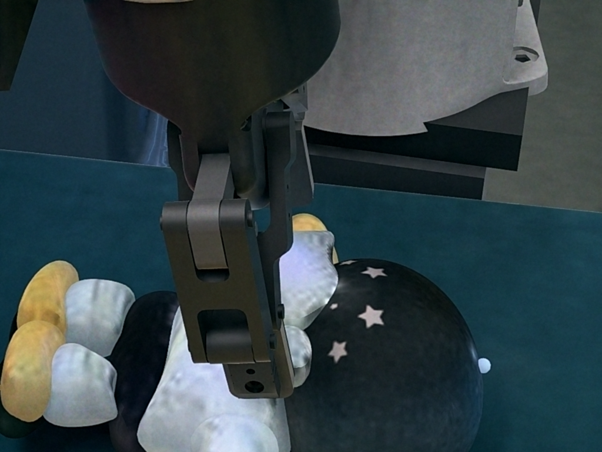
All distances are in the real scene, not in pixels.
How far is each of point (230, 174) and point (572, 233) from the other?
29.3 cm

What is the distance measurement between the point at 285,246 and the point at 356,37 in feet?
0.866

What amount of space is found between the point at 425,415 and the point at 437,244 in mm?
177

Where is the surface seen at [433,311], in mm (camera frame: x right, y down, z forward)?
(47, 31, 548)

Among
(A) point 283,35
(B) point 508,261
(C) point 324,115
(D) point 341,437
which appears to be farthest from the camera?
(C) point 324,115

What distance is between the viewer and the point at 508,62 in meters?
0.763

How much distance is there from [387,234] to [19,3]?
0.292 metres

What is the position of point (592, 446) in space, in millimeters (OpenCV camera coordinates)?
(113, 86, 597)

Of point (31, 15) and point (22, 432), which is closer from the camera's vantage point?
point (31, 15)

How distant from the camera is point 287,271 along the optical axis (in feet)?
1.803

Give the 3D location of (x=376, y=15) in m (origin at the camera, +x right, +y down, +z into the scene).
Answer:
(0.035, -0.098, 0.716)

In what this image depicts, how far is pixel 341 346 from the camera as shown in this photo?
532mm

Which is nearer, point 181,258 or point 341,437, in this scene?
point 181,258

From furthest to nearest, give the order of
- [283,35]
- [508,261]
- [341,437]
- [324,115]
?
1. [324,115]
2. [508,261]
3. [341,437]
4. [283,35]

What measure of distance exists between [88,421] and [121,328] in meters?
0.043

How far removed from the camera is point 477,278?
679 mm

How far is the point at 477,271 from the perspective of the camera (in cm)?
68.3

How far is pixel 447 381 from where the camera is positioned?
0.536m

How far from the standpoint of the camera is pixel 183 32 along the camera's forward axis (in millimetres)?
425

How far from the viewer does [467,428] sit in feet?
1.788

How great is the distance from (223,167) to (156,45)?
4.5cm

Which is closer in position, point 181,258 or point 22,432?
point 181,258

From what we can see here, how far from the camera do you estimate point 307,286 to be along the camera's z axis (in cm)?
54.5
